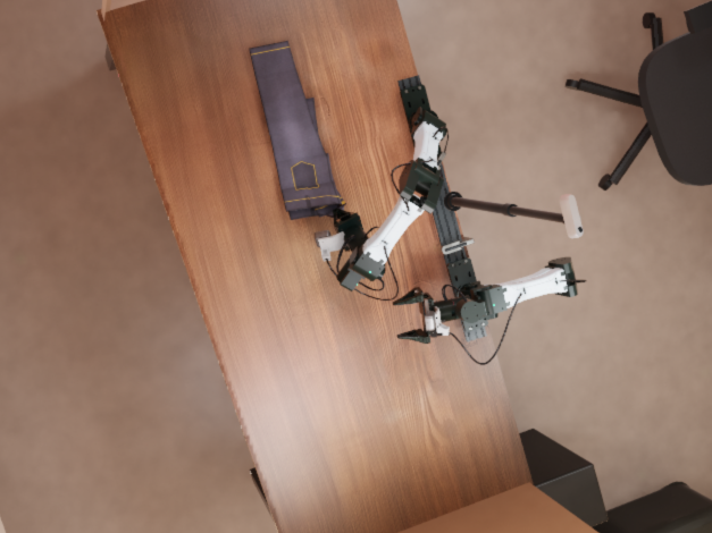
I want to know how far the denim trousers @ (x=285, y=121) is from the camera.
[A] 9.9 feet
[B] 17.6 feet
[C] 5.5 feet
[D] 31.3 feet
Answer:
[A] 9.9 feet
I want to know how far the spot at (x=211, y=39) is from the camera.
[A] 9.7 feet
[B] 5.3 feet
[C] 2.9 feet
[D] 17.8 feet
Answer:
[A] 9.7 feet
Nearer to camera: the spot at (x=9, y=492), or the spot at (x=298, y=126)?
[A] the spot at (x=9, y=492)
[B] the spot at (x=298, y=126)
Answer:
[B] the spot at (x=298, y=126)
